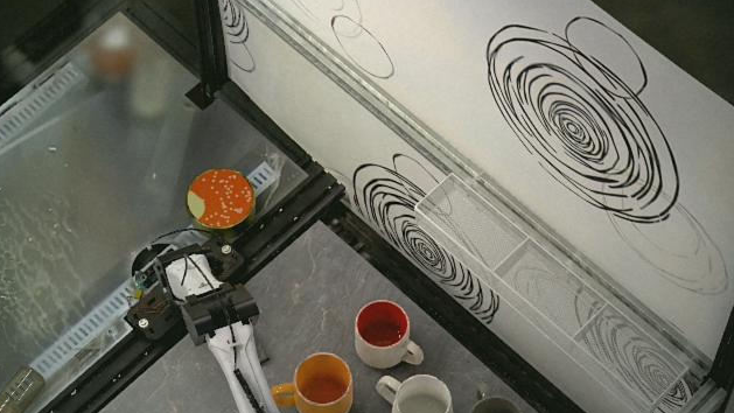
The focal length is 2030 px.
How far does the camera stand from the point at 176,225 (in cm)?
329.2

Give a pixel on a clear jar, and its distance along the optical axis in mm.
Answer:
(21, 392), 3100 mm

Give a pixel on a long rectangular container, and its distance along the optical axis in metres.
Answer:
(545,278), 2.864 metres

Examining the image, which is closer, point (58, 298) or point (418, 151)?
point (418, 151)

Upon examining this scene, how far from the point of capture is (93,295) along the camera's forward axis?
10.602 feet

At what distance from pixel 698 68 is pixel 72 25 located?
127.6cm

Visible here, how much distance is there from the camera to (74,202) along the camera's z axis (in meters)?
3.312

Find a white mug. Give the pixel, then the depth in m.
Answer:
[414, 408], 3.137 m

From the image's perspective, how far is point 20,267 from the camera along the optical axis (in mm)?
3255

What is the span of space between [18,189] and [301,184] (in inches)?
18.28

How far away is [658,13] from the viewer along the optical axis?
261.9 centimetres

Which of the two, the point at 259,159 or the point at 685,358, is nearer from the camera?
the point at 685,358

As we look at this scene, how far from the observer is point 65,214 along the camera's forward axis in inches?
130.01

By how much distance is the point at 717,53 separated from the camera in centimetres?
257.9

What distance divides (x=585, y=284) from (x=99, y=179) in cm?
92.1

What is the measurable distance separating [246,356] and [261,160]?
0.644 m

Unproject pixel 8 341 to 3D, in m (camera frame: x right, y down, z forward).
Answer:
(-0.564, 0.212, 3.194)

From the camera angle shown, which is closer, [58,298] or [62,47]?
[58,298]

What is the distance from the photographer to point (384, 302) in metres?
3.144

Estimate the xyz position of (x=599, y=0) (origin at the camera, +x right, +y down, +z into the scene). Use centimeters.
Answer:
(30.9, -27.4, 270.7)
